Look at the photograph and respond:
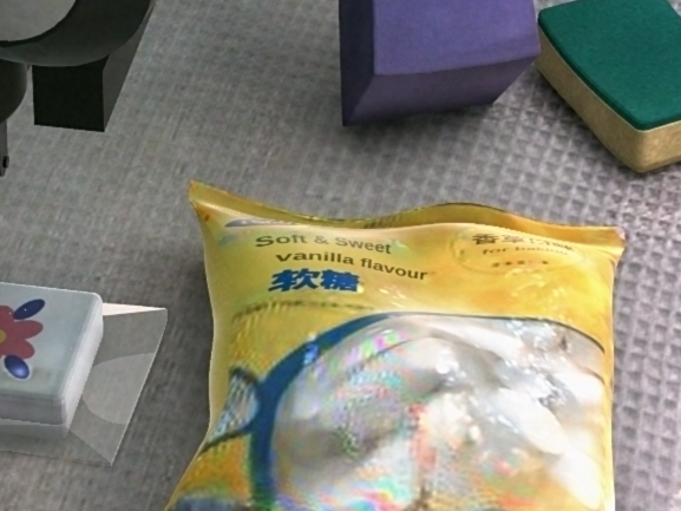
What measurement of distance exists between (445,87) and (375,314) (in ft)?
0.625

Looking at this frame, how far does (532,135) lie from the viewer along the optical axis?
1.492 m

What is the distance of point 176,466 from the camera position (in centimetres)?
130.7

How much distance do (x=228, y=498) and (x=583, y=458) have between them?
0.423 feet

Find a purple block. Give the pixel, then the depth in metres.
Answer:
(460, 25), 1.443 metres

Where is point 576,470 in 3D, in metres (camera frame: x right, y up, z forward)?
(0.084, -0.076, 1.249)

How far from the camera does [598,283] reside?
4.418 ft

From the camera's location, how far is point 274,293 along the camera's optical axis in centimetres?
131.1

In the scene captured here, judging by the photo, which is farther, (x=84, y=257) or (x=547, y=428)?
(x=84, y=257)

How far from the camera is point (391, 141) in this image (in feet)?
4.877

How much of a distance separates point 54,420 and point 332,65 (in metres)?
0.285

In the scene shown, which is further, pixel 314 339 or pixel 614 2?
pixel 614 2

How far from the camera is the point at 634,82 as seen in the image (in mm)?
1476

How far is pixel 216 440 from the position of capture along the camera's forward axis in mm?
1249

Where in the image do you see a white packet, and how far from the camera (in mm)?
(30, 367), 1321 mm

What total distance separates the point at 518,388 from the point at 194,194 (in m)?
0.190

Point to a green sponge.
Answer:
(608, 61)

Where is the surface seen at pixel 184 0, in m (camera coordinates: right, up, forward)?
(-0.070, 0.114, 1.575)

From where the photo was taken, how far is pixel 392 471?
124.5cm
